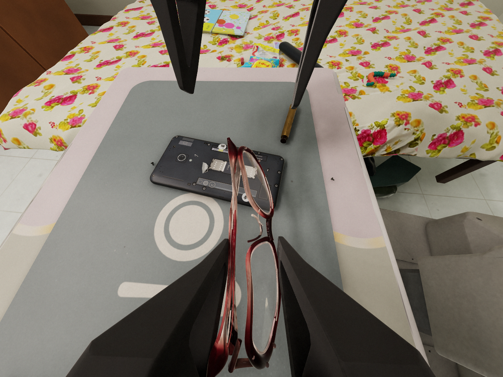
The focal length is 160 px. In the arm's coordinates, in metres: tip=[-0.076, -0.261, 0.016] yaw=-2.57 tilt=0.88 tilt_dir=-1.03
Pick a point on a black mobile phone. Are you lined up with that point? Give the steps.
Black mobile phone: at (176, 163)
Going straight down, the gripper lands at: (252, 251)
Gap right in the picture ≈ -0.093 m
Gap up in the picture ≈ 0.097 m
Picture right, in the arm's axes = (cos(yaw), sin(yaw)) = (cos(-2.57), sin(-2.57)) = (-0.841, -0.541)
Picture up, in the arm's axes = (-sin(yaw), cos(yaw)) = (0.541, -0.841)
Move = gap right · picture right + gap up · picture up = -0.093 · (-0.841, -0.541) + 0.097 · (0.541, -0.841) = (0.131, -0.031) m
Goal = tip + move = (-0.076, -0.261) + (0.131, -0.031) = (0.055, -0.292) m
Length of the move = √(0.131² + (-0.031)²) = 0.135 m
Lined up (within 0.02 m)? 0.135 ≥ 0.02, so no
